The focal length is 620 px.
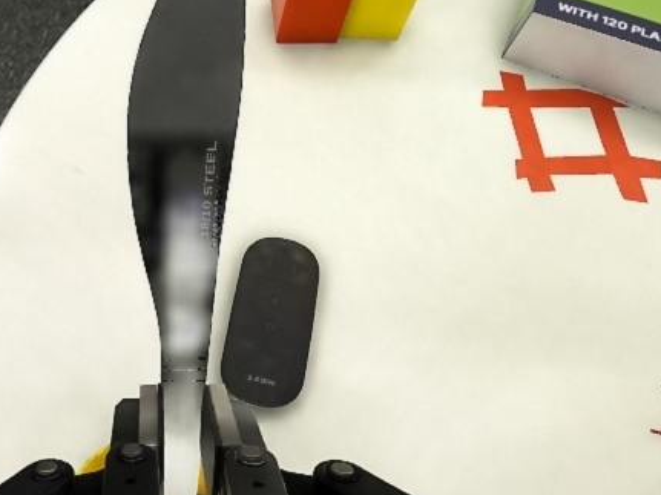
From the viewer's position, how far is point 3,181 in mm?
408

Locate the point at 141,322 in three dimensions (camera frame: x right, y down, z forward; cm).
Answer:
(-12.7, 5.0, 38.6)

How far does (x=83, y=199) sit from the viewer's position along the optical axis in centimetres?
41.9

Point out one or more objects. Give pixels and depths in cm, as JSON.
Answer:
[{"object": "silver knife", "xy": [183, 224], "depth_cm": 13.3}, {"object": "black remote control", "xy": [261, 339], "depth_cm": 39.5}]

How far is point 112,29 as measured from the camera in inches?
19.86

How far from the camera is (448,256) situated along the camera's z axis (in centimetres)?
47.7

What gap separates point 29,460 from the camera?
32.0 centimetres

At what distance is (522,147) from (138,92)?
462 millimetres

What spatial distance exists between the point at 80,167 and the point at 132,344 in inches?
5.63

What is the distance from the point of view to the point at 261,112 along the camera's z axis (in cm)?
50.0

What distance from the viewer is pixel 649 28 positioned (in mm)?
568

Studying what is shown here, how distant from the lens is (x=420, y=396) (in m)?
0.417

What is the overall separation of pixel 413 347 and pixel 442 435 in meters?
0.060

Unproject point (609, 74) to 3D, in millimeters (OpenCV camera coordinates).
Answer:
(186, -119, 580)
